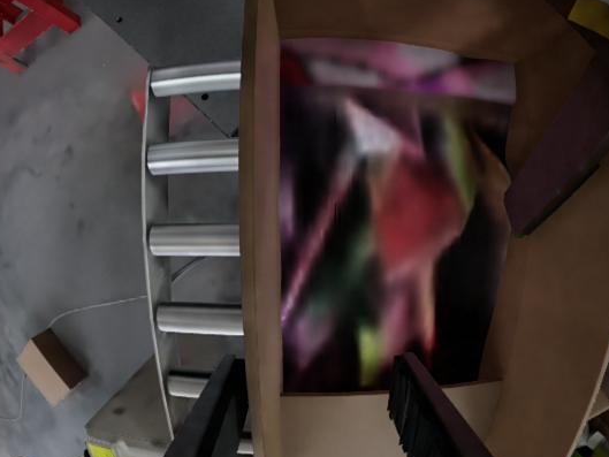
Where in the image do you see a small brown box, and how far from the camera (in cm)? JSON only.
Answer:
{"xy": [59, 370], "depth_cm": 76.1}

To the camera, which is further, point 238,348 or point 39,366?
point 39,366

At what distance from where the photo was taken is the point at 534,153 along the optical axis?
10.0 centimetres

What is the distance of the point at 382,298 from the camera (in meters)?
0.136

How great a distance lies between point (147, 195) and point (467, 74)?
241 mm

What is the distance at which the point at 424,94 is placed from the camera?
124mm

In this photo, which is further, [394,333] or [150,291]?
[150,291]

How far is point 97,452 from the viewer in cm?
27.2

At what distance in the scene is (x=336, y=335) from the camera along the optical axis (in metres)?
0.143

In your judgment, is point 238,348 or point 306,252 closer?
point 306,252

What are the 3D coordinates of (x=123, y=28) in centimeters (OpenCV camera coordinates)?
(-25.6, -29.1, 37.8)

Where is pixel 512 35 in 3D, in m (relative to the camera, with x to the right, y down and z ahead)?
(0.074, -0.071, 0.092)

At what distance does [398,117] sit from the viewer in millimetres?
126

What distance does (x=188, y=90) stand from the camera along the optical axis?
0.245 metres

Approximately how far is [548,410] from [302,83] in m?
0.156

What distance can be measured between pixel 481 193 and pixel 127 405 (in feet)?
1.391

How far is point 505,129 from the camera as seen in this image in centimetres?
12.7

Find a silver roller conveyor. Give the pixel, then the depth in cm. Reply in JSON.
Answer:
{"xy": [165, 240], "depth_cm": 24.9}

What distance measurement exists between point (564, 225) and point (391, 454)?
12.1 centimetres
